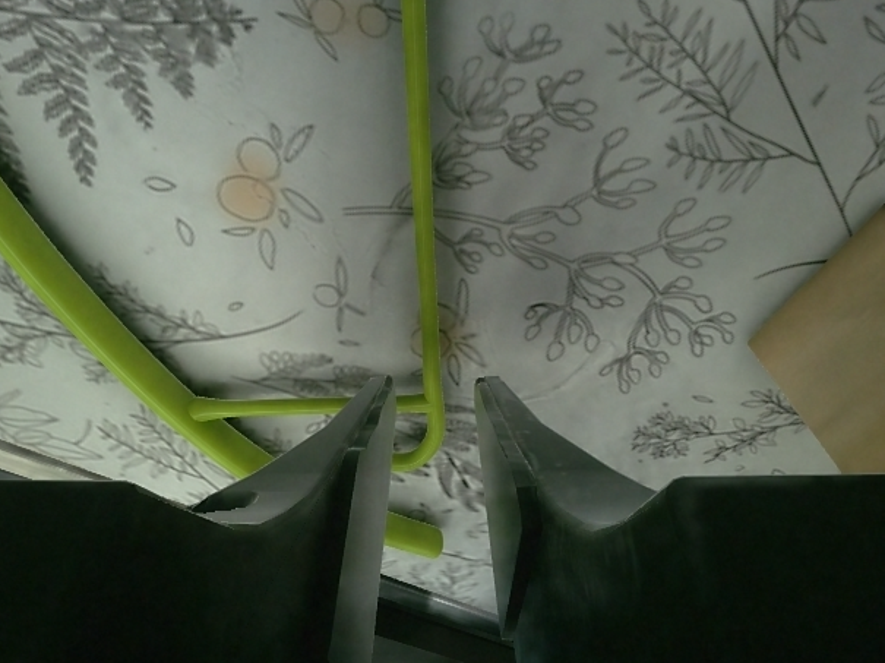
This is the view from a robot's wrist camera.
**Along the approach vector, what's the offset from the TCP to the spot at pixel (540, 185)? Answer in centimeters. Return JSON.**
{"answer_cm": 3}

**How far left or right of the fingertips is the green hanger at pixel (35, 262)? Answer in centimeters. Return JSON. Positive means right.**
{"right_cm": -9}

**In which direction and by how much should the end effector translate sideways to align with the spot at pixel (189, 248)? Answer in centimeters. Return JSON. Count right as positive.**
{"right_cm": -6}

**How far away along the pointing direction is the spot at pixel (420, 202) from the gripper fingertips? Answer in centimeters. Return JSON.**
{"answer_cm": 2}

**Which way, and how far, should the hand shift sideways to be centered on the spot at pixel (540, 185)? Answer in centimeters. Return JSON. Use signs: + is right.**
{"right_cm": 2}

